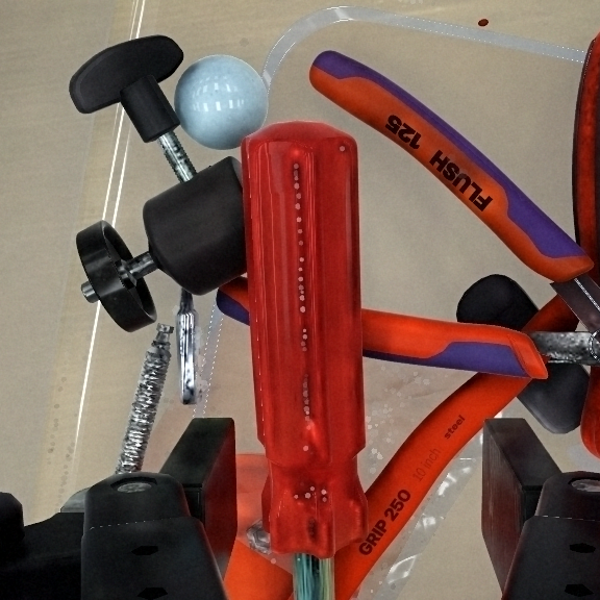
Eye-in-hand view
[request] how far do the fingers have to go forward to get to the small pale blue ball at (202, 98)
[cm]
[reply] About 7.7 cm.
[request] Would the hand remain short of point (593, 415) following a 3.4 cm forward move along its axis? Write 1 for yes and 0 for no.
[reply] 1
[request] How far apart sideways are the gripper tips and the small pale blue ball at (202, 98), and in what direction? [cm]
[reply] 3.9 cm left.
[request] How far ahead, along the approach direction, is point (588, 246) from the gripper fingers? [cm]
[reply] About 7.7 cm.
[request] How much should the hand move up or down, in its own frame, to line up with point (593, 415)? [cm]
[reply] 1.1 cm down.
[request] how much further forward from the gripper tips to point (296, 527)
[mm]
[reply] About 63 mm.
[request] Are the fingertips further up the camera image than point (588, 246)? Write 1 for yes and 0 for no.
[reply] 0.
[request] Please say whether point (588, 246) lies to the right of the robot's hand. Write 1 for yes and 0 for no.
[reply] 1
